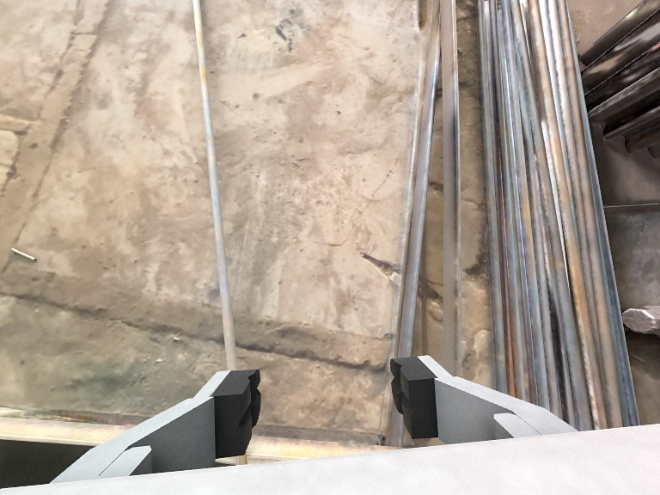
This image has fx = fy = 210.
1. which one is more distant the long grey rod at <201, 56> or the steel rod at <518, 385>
Farther: the long grey rod
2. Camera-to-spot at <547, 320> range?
Looks like 0.294 meters.
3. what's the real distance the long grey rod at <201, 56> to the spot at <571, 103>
Looks like 0.596 meters.
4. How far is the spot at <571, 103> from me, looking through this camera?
The spot at <571, 103> sits about 0.319 meters away.
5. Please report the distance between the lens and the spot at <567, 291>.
Somewhere near 0.283 meters.
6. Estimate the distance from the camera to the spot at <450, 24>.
About 0.303 meters.
